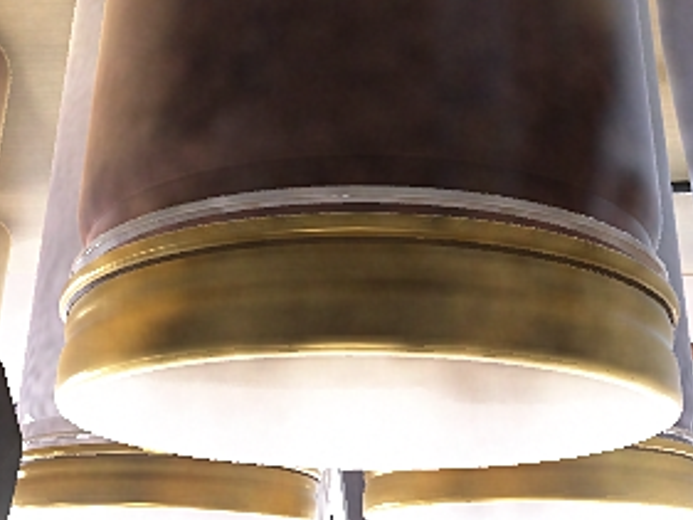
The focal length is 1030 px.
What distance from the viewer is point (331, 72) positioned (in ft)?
0.399

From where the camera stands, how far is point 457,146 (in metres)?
0.120

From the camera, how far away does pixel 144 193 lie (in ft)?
0.429

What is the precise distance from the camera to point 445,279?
0.114m

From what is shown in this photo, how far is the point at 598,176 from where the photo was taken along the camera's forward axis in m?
0.129

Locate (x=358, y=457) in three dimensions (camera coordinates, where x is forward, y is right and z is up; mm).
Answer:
(172, 2, -32)

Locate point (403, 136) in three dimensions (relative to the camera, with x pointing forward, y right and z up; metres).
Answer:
(0.119, 0.007, 0.014)

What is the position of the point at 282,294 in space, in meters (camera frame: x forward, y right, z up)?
(0.114, -0.007, -0.004)

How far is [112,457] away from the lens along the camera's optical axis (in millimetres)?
264

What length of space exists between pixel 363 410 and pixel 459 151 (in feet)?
0.121

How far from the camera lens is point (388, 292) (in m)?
0.112

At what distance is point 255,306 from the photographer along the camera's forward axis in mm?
114

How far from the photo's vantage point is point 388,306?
112 millimetres

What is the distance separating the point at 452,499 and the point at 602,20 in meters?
0.134

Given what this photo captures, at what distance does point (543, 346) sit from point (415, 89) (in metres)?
0.033
